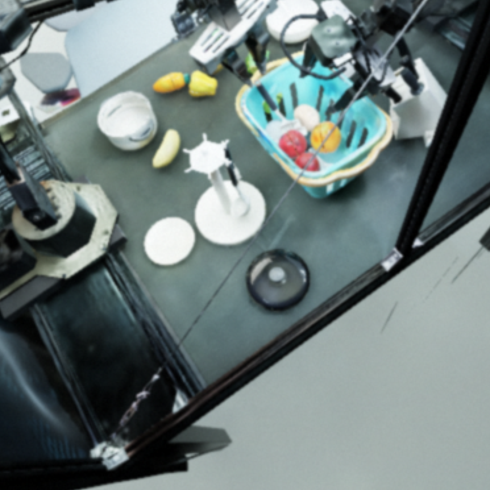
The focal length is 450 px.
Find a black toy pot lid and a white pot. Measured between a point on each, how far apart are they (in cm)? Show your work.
Black toy pot lid: pixel (273, 278), depth ≈ 77.6 cm
White pot: pixel (136, 113), depth ≈ 100.6 cm
Gap across the image ≈ 46.8 cm
Depth gap = 100.6 − 77.6 = 23.0 cm
Straight-line distance = √(gap across the image² + depth gap²) = √(46.8² + 23.0²) = 52.1 cm
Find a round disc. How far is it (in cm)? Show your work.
Pixel: (181, 236)
Edges: (145, 241), (193, 241)
Span in the image = 193 − 145 = 48 px
Real span ≈ 9.7 cm
Distance = focal length × real span / span in the image = 450 × 9.7 / 48 = 90.9 cm
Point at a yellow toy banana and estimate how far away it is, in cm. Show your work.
Pixel: (163, 156)
Edges: (159, 168), (177, 131)
Span in the image = √((177 − 159)² + (168 − 131)²) = 41 px
Real span ≈ 8.7 cm
Distance = focal length × real span / span in the image = 450 × 8.7 / 41 = 95.5 cm
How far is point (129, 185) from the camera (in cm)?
94.2
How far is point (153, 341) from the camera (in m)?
0.794
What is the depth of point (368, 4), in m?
1.007
